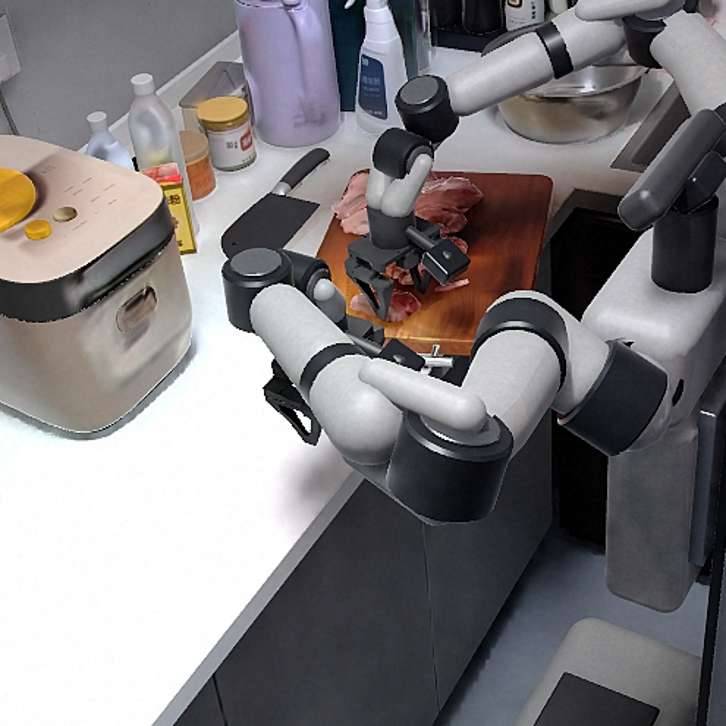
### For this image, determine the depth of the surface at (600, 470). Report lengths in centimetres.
225 cm

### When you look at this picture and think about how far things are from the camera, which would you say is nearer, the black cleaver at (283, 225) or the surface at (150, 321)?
the surface at (150, 321)

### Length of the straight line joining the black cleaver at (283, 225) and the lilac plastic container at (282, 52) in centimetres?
27 cm

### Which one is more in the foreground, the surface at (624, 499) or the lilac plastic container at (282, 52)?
the surface at (624, 499)

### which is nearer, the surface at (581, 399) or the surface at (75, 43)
the surface at (581, 399)

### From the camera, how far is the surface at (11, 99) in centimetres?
191 cm

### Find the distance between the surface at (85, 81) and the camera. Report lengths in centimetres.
204 cm

